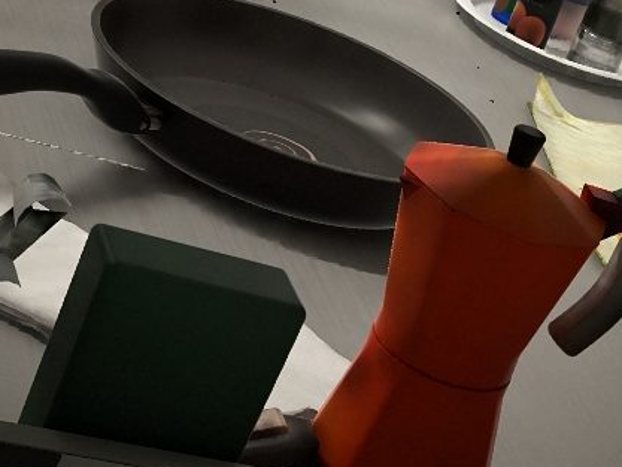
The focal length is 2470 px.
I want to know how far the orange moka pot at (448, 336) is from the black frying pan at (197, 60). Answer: 0.71 m
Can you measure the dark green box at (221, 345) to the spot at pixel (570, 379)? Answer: 0.57 m
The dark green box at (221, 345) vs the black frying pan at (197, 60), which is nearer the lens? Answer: The dark green box
